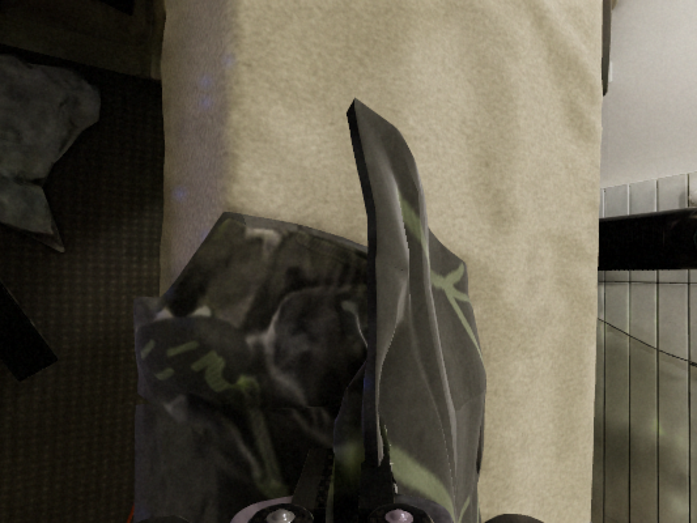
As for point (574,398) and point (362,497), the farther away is point (574,398).
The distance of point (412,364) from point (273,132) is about 0.158 m.
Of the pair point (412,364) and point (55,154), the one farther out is point (55,154).
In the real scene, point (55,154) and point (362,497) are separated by 1.227 m, point to point.
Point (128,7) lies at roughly 0.704 m from the camera.
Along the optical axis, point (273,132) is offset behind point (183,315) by 0.039 m.
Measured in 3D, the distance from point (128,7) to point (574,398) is 0.888 m.
